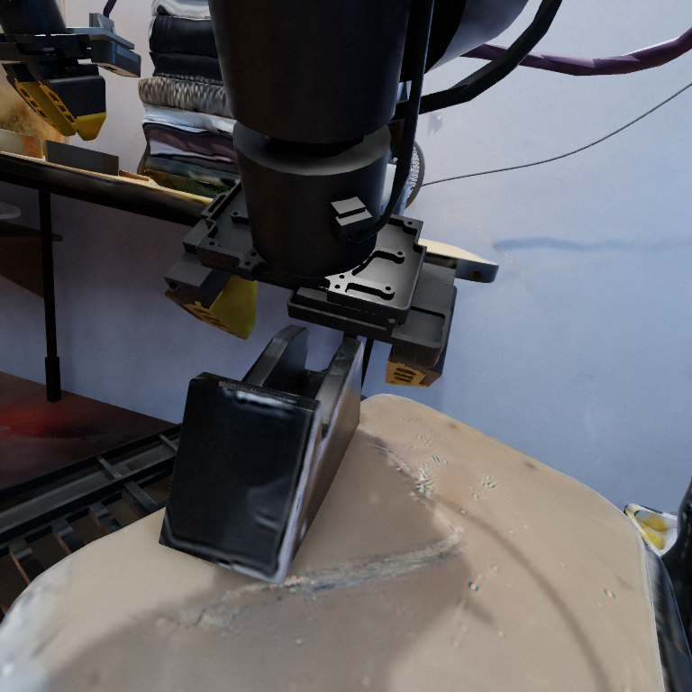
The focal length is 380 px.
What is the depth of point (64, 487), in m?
0.196
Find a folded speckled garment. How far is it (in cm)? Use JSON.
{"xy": [168, 87], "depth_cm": 39.2}
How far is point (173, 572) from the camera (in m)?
0.159
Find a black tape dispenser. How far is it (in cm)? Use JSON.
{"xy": [262, 513], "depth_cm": 15.9}
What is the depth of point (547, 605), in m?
0.183
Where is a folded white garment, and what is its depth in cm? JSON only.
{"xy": [194, 122], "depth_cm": 39.9}
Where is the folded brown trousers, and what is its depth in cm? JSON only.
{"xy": [185, 148], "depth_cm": 40.2}
